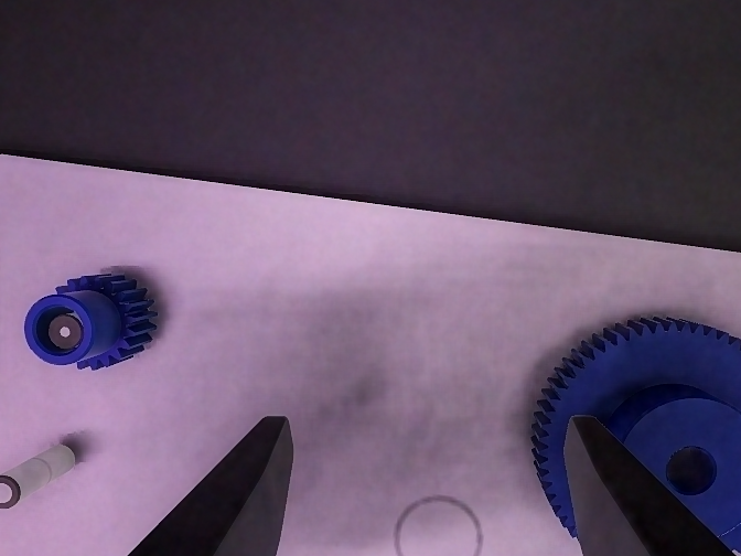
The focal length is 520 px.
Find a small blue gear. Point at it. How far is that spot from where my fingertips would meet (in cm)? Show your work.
Where the fingertips would meet: at (428, 435), depth ≈ 9.8 cm
Small blue gear: at (116, 339), depth ≈ 12.3 cm
Forward = object depth − fingertip depth = 12.3 − 9.8 = 2.5 cm
Right of the fingertips ≈ -7.3 cm
Down from the fingertips ≈ -1.5 cm
Total distance = √(forward² + right² + down²) = √(2.5² + (-7.3)² + (-1.5)²) = 7.9 cm
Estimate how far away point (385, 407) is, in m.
0.135
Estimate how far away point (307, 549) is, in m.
0.137
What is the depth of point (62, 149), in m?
0.138
